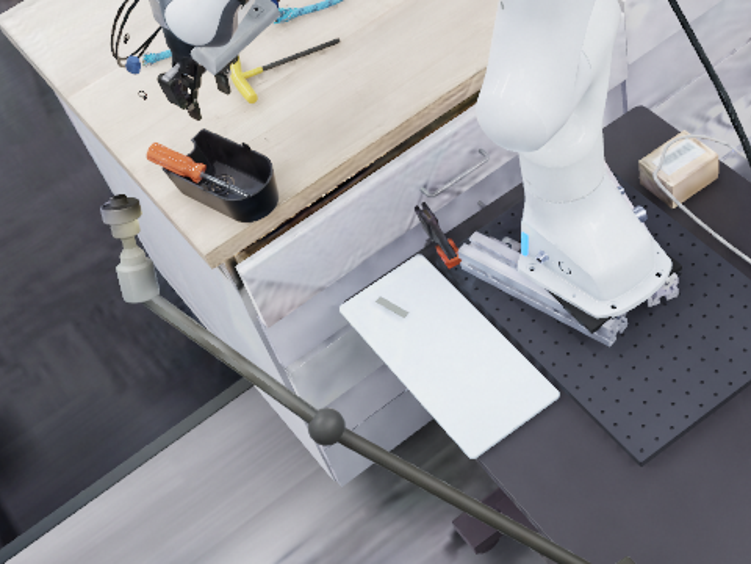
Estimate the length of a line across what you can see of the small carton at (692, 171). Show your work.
True span ≈ 8.2 cm
Edges: (668, 147), (707, 186)
Span in pixels = √((707 − 668)² + (186 − 147)²) = 55 px
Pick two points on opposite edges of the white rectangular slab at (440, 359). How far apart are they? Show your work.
True span ≈ 15.4 cm
Edges: (408, 388), (486, 319)
Span in pixels = √((486 − 408)² + (388 − 319)²) = 104 px
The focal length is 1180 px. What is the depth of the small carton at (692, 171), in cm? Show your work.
Depth = focal length × true span / span in pixels = 1180 × 8.2 / 55 = 175.9 cm
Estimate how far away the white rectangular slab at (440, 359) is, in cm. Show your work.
Depth = focal length × true span / span in pixels = 1180 × 15.4 / 104 = 174.7 cm
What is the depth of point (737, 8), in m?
2.15
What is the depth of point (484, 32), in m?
1.89
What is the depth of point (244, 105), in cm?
189.2
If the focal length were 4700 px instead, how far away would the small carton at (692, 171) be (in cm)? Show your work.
Depth = focal length × true span / span in pixels = 4700 × 8.2 / 55 = 700.7 cm
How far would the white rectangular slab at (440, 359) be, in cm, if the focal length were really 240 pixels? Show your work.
Depth = focal length × true span / span in pixels = 240 × 15.4 / 104 = 35.5 cm
